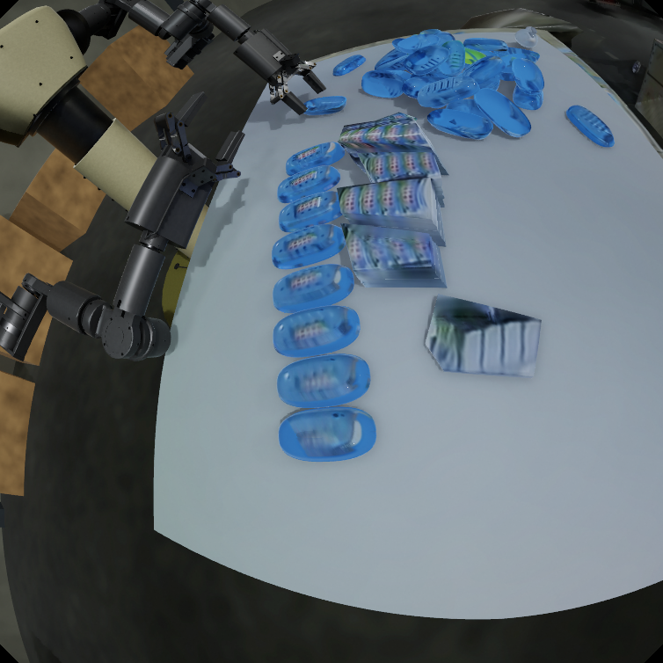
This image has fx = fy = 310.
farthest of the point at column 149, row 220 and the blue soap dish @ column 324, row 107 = the blue soap dish @ column 324, row 107
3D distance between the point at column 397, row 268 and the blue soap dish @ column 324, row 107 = 49.9 centimeters
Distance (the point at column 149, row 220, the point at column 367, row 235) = 26.2 centimeters
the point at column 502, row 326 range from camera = 29.2 centimeters
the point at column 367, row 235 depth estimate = 35.2 centimeters
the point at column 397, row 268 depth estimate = 32.5 centimeters
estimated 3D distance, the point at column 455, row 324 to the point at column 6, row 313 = 68.9 centimeters
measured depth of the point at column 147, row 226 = 31.3 centimeters
